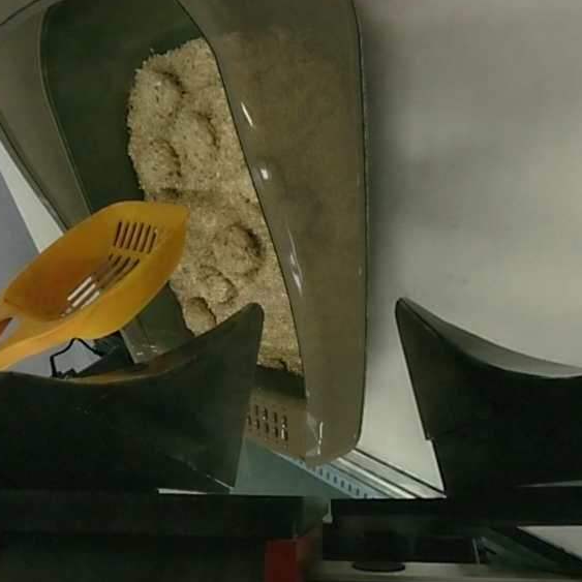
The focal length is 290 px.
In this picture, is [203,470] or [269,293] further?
[269,293]

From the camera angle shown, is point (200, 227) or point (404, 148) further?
point (200, 227)

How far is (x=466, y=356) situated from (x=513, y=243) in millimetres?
133

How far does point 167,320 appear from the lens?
36.2cm

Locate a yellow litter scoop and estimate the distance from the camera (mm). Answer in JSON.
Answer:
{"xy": [64, 258], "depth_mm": 236}

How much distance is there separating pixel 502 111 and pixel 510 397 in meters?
0.159

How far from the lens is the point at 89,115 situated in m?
0.254

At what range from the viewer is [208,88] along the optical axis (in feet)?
0.694

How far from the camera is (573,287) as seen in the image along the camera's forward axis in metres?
0.154

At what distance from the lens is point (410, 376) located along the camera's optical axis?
0.413 feet

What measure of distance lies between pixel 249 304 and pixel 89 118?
241mm

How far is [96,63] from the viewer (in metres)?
0.232

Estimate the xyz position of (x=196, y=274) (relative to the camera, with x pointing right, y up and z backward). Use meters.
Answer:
(-0.092, 0.020, -0.307)

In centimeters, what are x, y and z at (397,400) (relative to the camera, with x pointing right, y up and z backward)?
(10.7, -10.4, -27.4)

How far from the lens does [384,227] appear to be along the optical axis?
7.95 inches

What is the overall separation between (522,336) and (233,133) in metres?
0.256

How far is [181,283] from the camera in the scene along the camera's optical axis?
33.1 centimetres
